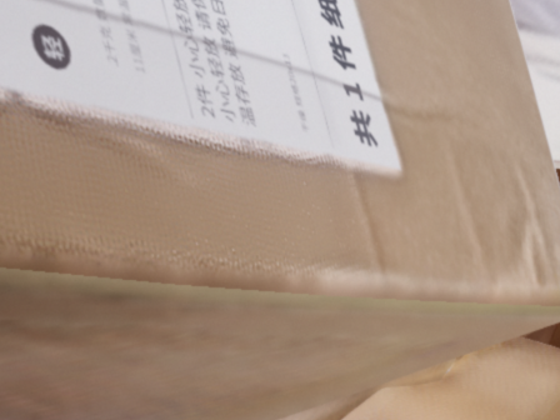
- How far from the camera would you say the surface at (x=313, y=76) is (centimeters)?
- Looks like 17.3 centimeters.
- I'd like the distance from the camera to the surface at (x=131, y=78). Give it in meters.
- It's roughly 0.142 meters from the lens.
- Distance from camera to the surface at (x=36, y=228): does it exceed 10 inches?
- no
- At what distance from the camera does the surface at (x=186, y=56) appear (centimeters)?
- Around 15.2 centimeters.
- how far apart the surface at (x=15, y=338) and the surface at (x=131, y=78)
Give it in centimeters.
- Straight line: 3.2 centimeters.
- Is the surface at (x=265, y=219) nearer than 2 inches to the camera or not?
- no
